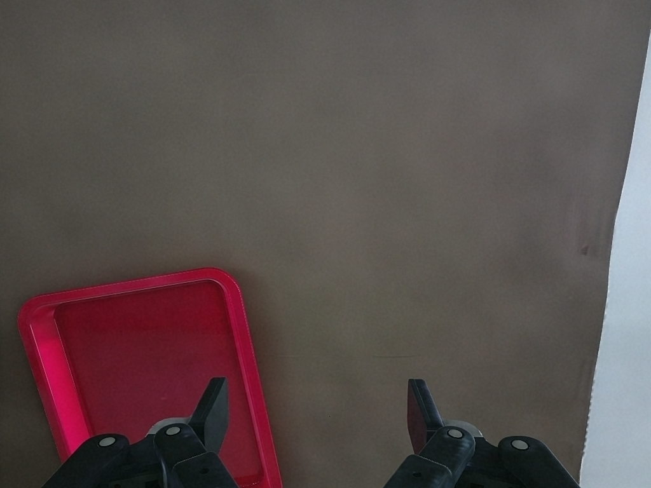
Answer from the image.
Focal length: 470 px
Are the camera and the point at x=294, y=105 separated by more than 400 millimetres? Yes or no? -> Yes.
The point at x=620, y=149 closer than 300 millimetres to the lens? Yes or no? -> No.
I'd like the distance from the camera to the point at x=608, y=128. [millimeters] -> About 548 millimetres.
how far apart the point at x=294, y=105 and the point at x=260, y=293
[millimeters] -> About 229 millimetres.
